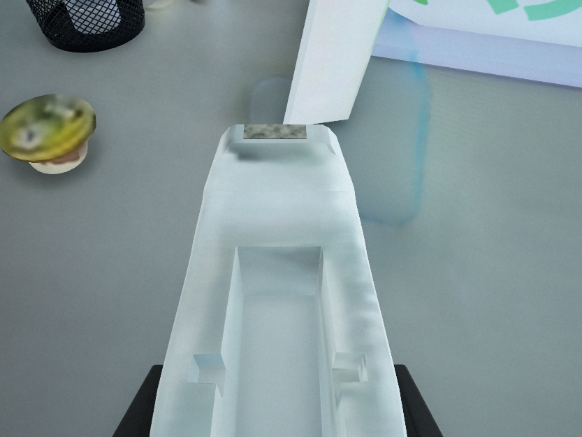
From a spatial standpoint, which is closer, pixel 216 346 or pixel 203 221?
pixel 216 346

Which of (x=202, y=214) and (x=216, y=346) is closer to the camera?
(x=216, y=346)

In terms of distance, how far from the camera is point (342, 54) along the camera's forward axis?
0.225m

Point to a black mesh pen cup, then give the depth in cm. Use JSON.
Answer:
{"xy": [108, 40], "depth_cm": 30.9}

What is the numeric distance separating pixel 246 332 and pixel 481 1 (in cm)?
27.8

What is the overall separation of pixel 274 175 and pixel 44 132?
164 mm

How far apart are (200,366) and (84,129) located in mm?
180

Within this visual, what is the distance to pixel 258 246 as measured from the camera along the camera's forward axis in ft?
0.394

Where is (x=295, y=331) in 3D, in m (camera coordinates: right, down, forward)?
(0.001, 0.034, 0.134)

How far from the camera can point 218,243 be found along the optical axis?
121mm

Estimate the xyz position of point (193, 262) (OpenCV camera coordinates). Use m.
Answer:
(-0.025, 0.011, 0.115)

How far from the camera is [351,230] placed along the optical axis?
12.5 centimetres

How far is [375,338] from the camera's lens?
0.093 metres

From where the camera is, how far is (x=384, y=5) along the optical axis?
0.205 metres

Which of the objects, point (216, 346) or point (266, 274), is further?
point (266, 274)

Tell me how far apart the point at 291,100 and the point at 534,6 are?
0.585ft

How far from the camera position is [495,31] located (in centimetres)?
31.2

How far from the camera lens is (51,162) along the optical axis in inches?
8.99
